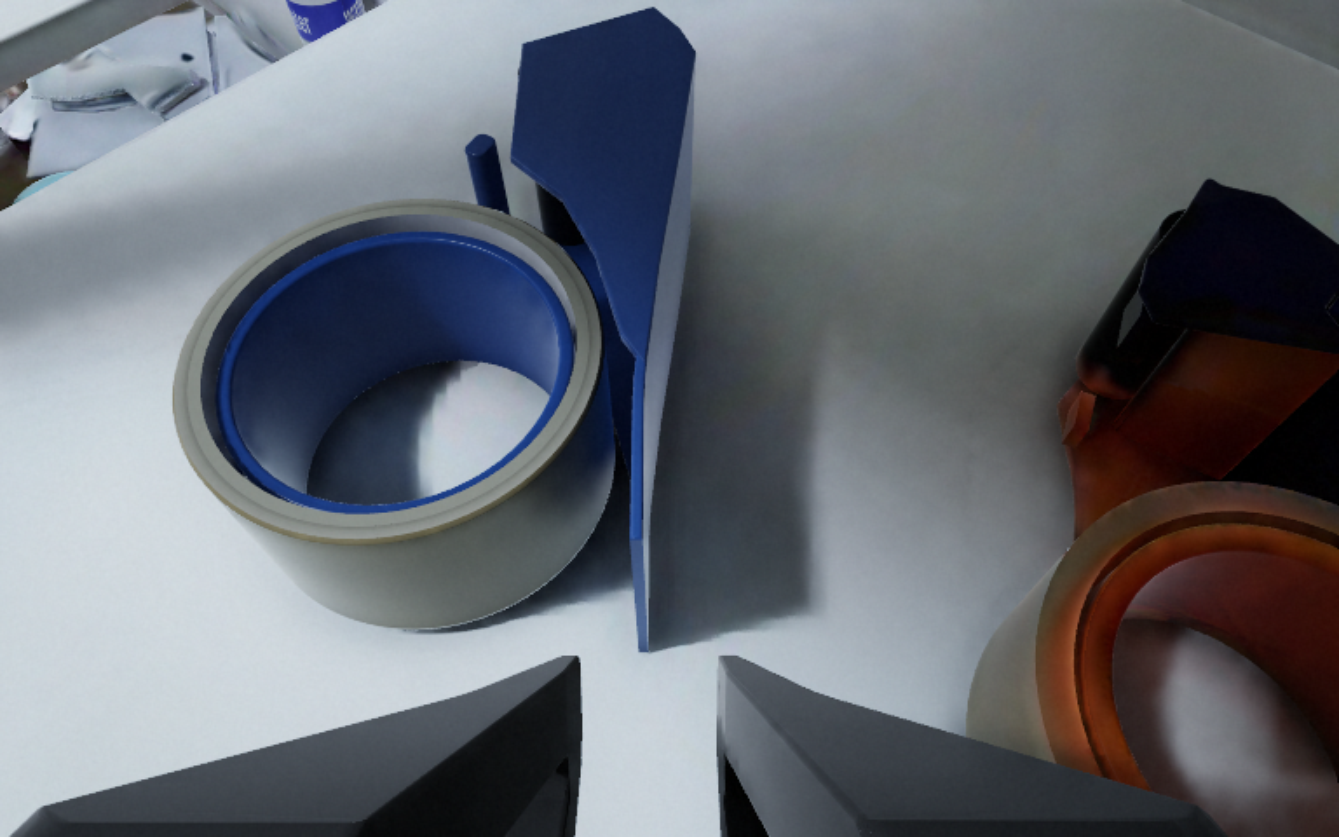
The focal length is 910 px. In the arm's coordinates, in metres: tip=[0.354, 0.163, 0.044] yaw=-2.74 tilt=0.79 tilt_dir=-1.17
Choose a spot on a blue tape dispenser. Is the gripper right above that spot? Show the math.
Blue tape dispenser: pixel (605, 163)
Going straight down, the gripper lands at: (655, 807)
Offset right in the image ≈ -0.012 m
Offset up in the image ≈ 0.123 m
Image right, in the arm's axes = (cos(yaw), sin(yaw)) = (cos(-2.74), sin(-2.74)) = (-0.920, -0.391)
Image up, in the arm's axes = (-sin(yaw), cos(yaw)) = (0.391, -0.920)
Move = offset right × image right + offset up × image up = -0.012 × (-0.920, -0.391) + 0.123 × (0.391, -0.920) = (0.059, -0.108) m
New position = tip + move = (0.354, 0.163) + (0.059, -0.108) = (0.413, 0.055) m
Length of the move = √(0.059² + (-0.108)²) = 0.123 m
Lined up (within 0.02 m)? 0.123 ≥ 0.02, so no
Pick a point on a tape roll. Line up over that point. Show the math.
Tape roll: pixel (454, 581)
Going straight down, the gripper lands at: (655, 807)
Offset right in the image ≈ -0.040 m
Offset up in the image ≈ 0.038 m
Image right, in the arm's axes = (cos(yaw), sin(yaw)) = (cos(-2.74), sin(-2.74)) = (-0.920, -0.391)
Image up, in the arm's axes = (-sin(yaw), cos(yaw)) = (0.391, -0.920)
Move = offset right × image right + offset up × image up = -0.040 × (-0.920, -0.391) + 0.038 × (0.391, -0.920) = (0.052, -0.019) m
New position = tip + move = (0.354, 0.163) + (0.052, -0.019) = (0.406, 0.144) m
Length of the move = √(0.052² + (-0.019)²) = 0.055 m
Lined up already (within 0.02 m)? 0.055 ≥ 0.02, so no
